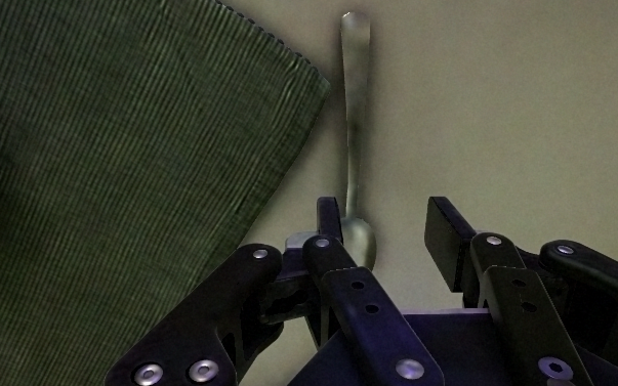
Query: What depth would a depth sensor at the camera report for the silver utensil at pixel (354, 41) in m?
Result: 0.213 m
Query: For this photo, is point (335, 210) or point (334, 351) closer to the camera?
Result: point (334, 351)
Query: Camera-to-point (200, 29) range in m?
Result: 0.213 m
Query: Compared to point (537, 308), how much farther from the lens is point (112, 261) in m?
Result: 0.167 m
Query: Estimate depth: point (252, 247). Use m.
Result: 0.124 m
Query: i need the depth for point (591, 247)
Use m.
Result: 0.267 m
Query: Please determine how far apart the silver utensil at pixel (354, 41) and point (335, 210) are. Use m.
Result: 0.102 m
